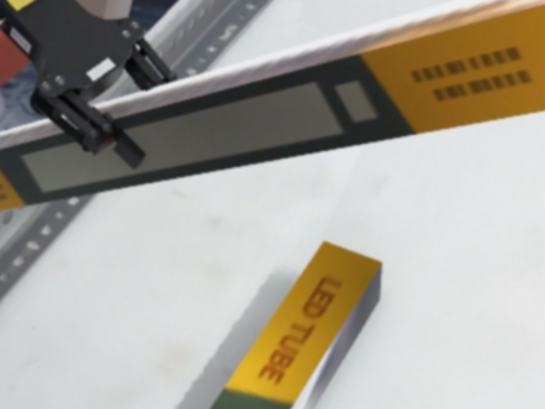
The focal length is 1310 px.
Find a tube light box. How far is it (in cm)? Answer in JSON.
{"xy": [293, 346], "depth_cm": 91.6}
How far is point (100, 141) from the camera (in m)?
0.821
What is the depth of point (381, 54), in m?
0.631
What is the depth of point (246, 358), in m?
0.910
